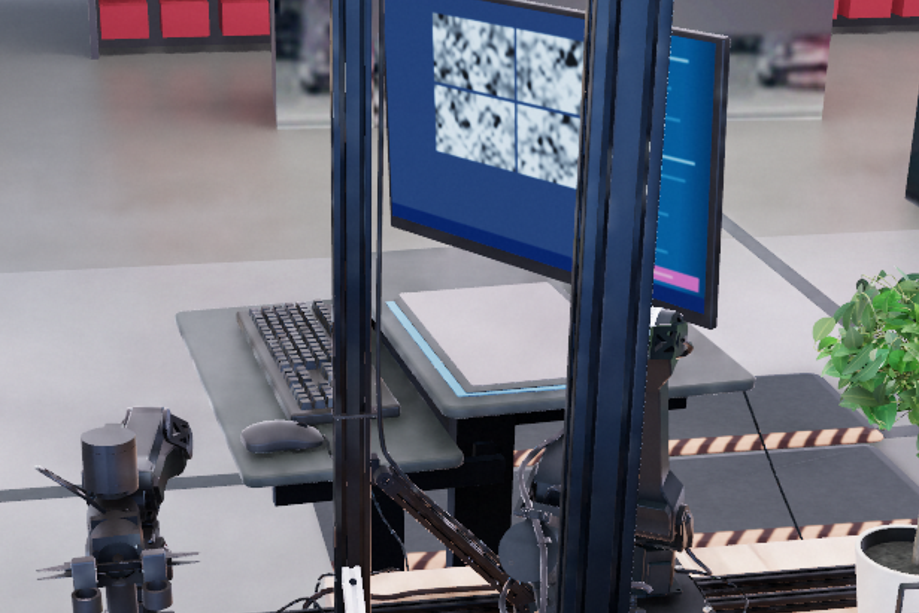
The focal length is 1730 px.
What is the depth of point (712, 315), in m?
2.202
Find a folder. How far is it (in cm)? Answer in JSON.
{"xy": [427, 346], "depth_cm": 251.6}
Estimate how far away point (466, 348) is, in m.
2.502
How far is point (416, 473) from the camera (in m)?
2.349
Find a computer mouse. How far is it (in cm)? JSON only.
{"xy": [302, 436], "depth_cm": 234.8}
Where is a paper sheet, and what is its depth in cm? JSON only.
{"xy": [497, 331], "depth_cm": 256.5}
